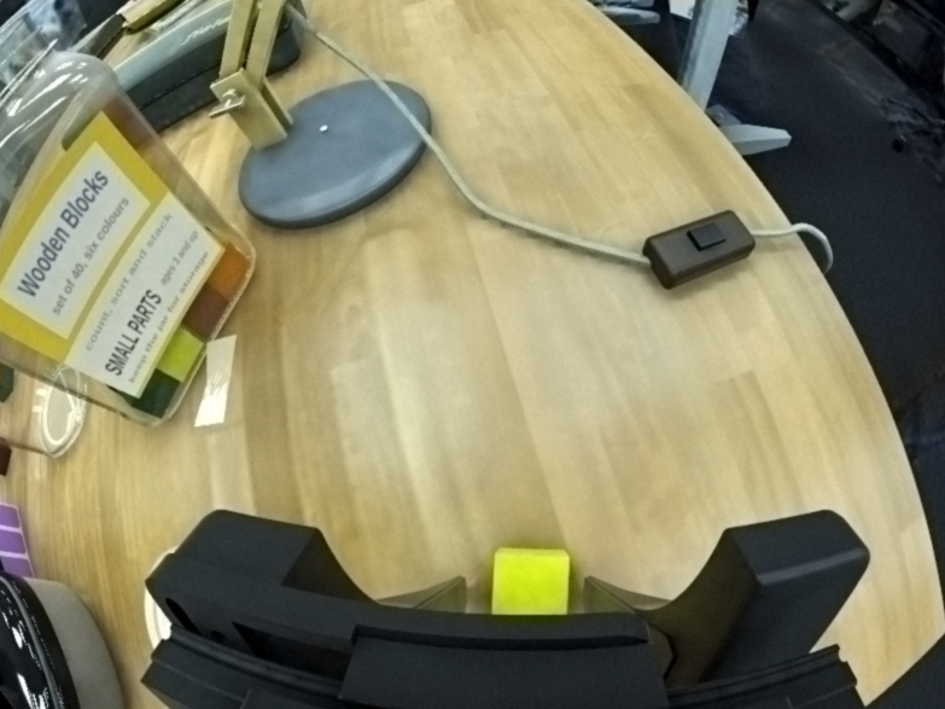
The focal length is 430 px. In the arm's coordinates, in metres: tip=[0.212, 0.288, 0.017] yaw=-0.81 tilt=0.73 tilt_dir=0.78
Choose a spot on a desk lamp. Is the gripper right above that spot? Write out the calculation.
Desk lamp: pixel (365, 141)
Going straight down, the gripper lands at: (525, 581)
Error right in the image ≈ -0.095 m
Error up in the image ≈ 0.227 m
Image right, in the arm's axes = (cos(yaw), sin(yaw)) = (cos(-0.81), sin(-0.81)) = (0.689, -0.724)
Image up, in the arm's axes = (-sin(yaw), cos(yaw)) = (0.724, 0.689)
Move = error right × image right + error up × image up = -0.095 × (0.689, -0.724) + 0.227 × (0.724, 0.689) = (0.099, 0.225) m
Target = tip + move = (0.212, 0.288) + (0.099, 0.225) = (0.311, 0.513) m
Distance to move = √(0.099² + 0.225²) = 0.246 m
Lined up (within 0.02 m)? 0.246 ≥ 0.02, so no
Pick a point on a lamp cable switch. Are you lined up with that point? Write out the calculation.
Lamp cable switch: pixel (693, 248)
Going straight down, the gripper lands at: (525, 581)
Error right in the image ≈ 0.080 m
Error up in the image ≈ 0.142 m
Image right, in the arm's axes = (cos(yaw), sin(yaw)) = (cos(-0.81), sin(-0.81)) = (0.689, -0.724)
Image up, in the arm's axes = (-sin(yaw), cos(yaw)) = (0.724, 0.689)
Move = error right × image right + error up × image up = 0.080 × (0.689, -0.724) + 0.142 × (0.724, 0.689) = (0.158, 0.040) m
Target = tip + move = (0.212, 0.288) + (0.158, 0.040) = (0.370, 0.328) m
Distance to move = √(0.158² + 0.040²) = 0.163 m
Lined up (within 0.02 m)? 0.163 ≥ 0.02, so no
